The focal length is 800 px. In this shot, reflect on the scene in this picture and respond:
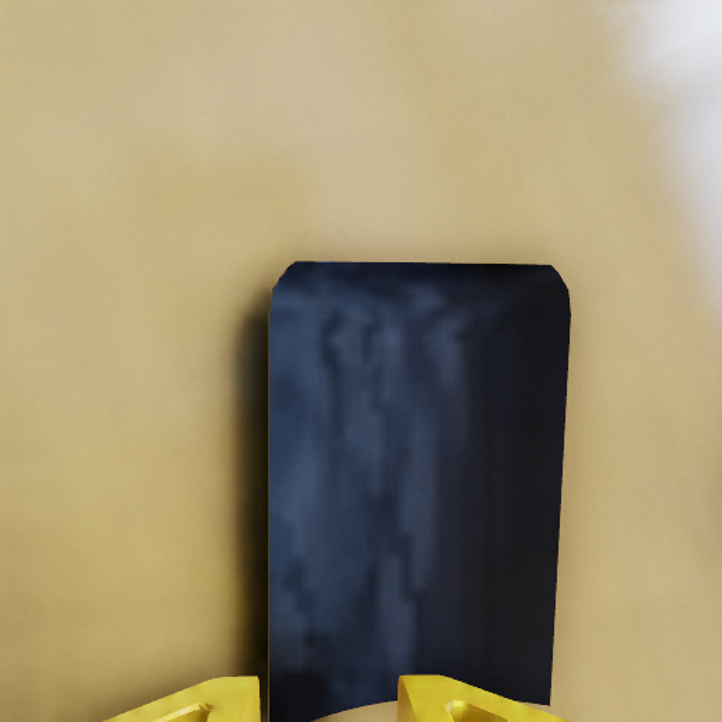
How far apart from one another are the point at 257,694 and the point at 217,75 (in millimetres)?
70

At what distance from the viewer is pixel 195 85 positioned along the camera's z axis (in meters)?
0.090

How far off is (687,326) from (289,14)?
0.065m

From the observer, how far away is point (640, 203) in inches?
4.11

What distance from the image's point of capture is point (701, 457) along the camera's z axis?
0.112m

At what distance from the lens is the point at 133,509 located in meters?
0.096

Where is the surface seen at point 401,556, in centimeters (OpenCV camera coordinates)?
(0.5, 2.5, 10.2)

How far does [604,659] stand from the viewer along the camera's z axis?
11.3 cm

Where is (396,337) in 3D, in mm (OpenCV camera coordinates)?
(4, -3, 98)

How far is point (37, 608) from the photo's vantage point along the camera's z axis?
95 mm

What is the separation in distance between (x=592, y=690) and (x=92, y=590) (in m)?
0.070

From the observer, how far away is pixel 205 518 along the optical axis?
0.098m

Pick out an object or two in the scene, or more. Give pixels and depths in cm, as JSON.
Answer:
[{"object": "black battery cover", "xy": [436, 406], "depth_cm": 10.0}]

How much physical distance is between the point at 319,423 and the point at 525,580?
0.111ft

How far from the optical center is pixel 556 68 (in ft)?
0.326
